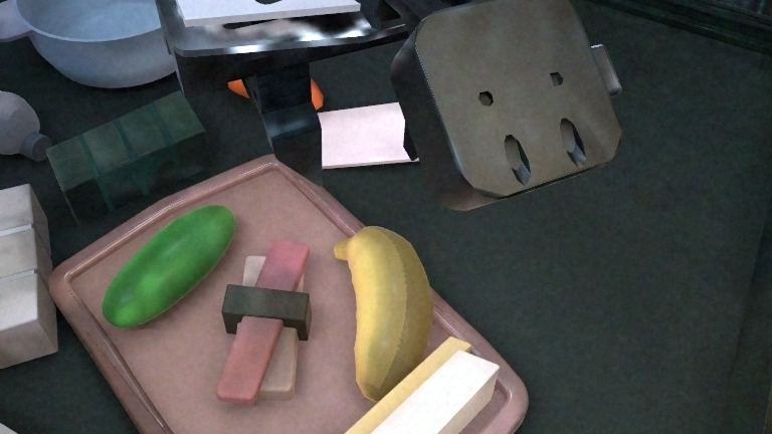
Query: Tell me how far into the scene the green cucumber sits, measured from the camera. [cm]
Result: 36.3 cm
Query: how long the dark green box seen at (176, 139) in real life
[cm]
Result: 8.5 cm
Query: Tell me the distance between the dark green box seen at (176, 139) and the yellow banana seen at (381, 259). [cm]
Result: 15.1 cm
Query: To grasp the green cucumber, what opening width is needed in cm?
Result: 3.3 cm
